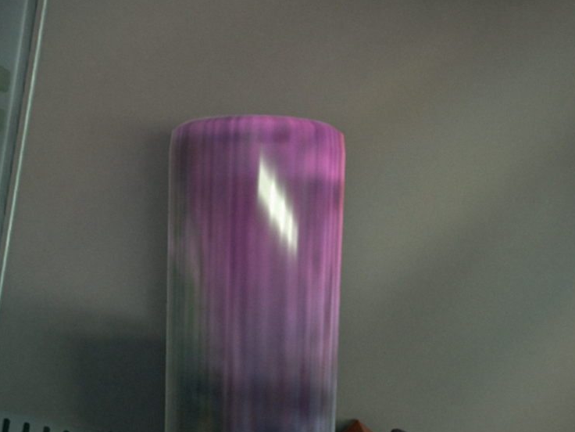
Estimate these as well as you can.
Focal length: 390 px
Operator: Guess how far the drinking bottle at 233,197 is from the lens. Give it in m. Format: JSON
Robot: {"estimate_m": 0.128}
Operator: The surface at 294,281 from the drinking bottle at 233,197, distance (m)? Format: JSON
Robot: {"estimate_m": 0.035}
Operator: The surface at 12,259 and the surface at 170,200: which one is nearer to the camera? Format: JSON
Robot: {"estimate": "surface at 170,200"}
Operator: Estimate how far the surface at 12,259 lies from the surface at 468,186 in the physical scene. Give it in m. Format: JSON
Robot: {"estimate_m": 0.239}
